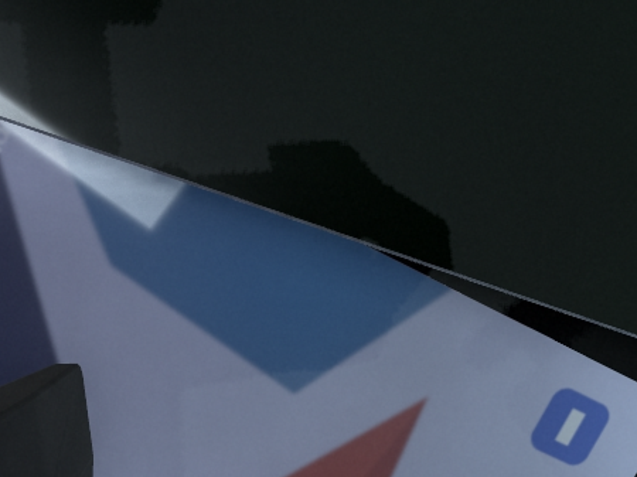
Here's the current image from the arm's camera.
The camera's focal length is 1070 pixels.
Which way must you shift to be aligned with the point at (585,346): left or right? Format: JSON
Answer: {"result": "right"}
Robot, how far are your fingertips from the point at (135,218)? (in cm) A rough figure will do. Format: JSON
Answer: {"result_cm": 5}
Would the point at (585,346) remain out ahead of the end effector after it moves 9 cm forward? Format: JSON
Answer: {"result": false}
